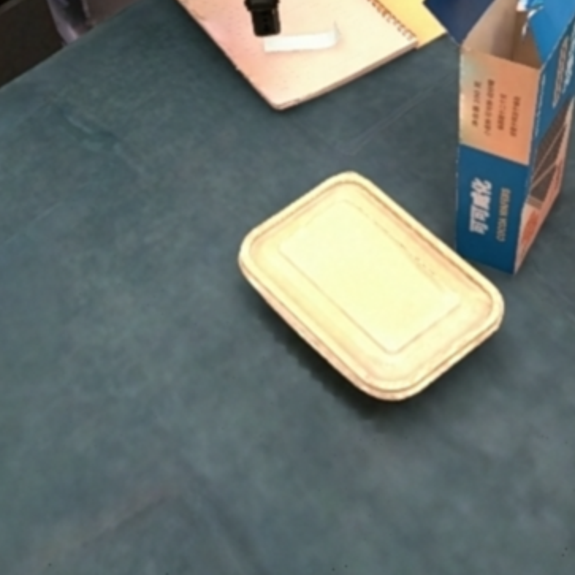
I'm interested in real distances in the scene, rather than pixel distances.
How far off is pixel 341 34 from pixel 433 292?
13.31 inches

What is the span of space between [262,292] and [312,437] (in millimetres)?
111

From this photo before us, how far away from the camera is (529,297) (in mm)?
851

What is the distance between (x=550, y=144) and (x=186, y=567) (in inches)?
15.37

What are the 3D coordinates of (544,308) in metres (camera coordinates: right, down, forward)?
(0.193, 0.015, 0.844)

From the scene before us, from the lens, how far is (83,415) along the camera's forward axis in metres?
0.827

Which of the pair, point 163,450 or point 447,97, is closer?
point 163,450

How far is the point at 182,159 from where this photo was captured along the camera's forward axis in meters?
0.966

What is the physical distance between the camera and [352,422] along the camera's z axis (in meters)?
0.803

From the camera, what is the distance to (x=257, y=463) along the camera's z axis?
791 millimetres

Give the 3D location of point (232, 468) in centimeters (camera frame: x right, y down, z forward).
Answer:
(-3.9, 12.7, 79.1)

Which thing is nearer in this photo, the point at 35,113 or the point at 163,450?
the point at 163,450

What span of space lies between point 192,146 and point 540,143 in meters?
0.326

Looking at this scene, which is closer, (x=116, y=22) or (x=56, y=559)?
(x=56, y=559)

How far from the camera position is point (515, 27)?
80.3 cm

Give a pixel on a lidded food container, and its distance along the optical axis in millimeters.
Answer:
(277, 308), 805 millimeters

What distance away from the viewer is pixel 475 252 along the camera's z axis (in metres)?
0.865

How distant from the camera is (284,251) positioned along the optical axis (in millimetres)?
823
